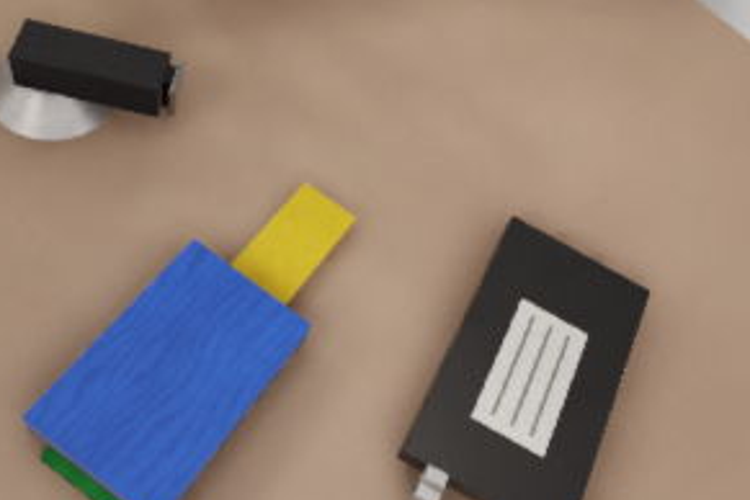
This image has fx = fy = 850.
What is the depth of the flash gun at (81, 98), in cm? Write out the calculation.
Actual span ≈ 4.8 cm
Edge pixels: (73, 136), (97, 36)
Span in the image = √((97 − 73)² + (136 − 36)²) = 103 px
Depth = focal length × actual span / span in the image = 850 × 4.8 / 103 = 39.6 cm
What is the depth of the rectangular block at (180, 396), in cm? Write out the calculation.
Actual span ≈ 6.3 cm
Edge pixels: (102, 335), (231, 436)
Span in the image = √((231 − 102)² + (436 − 335)²) = 164 px
Depth = focal length × actual span / span in the image = 850 × 6.3 / 164 = 32.7 cm
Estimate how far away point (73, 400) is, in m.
0.31
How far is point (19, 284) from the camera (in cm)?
34.8
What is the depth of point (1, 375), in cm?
32.8
